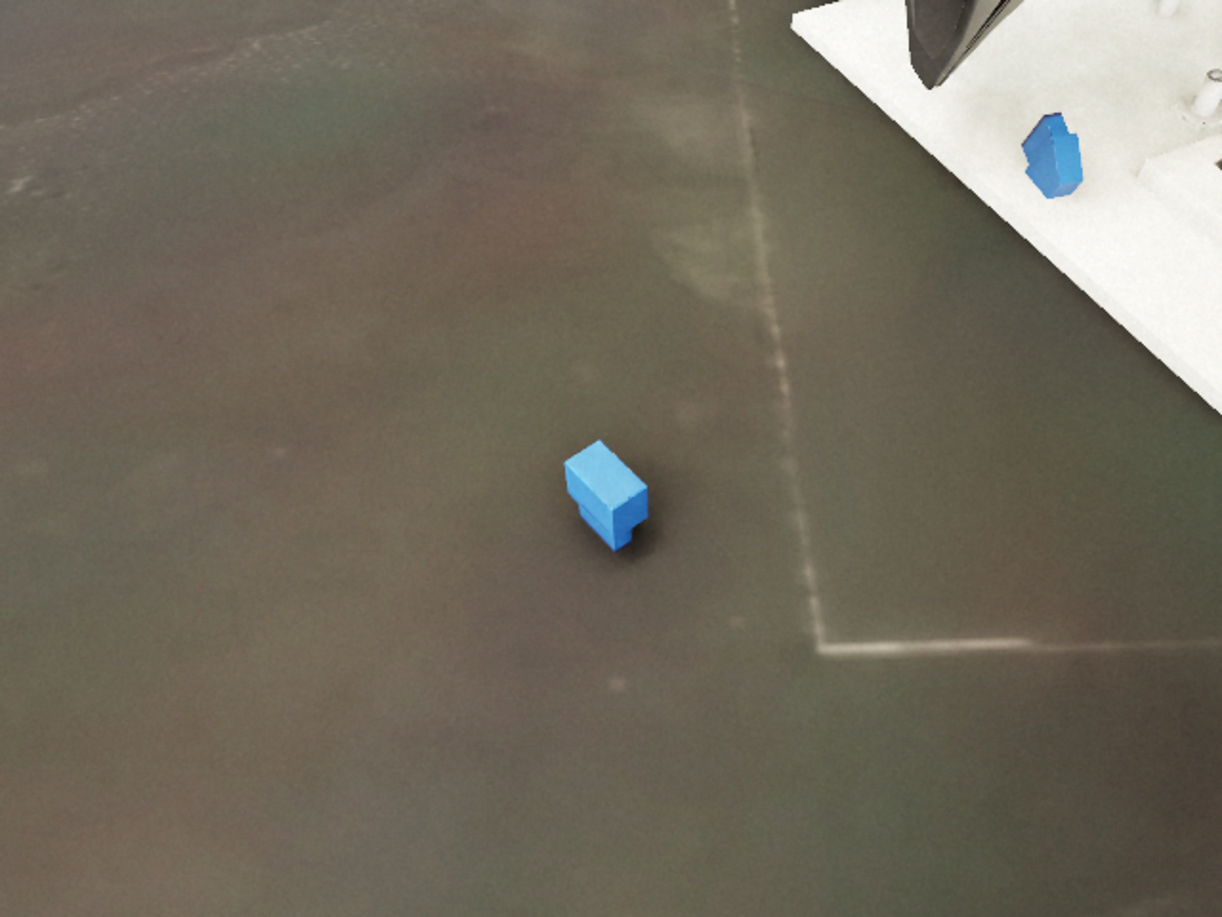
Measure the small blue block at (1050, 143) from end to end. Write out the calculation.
Physical size ≈ 2.9 cm
Edges: (1046, 114), (1058, 196)
Size in the image = √((1058 - 1046)² + (196 - 114)²) = 83 px
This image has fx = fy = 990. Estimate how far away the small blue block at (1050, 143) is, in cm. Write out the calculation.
Distance from the camera = focal length · physical size / size in the image = 990 · 2.9 / 83 = 34.6 cm
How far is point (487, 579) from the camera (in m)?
0.279
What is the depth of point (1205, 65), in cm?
41.0
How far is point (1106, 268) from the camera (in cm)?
33.8
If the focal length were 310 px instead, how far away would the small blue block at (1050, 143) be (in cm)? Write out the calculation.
Distance from the camera = focal length · physical size / size in the image = 310 · 2.9 / 83 = 10.8 cm
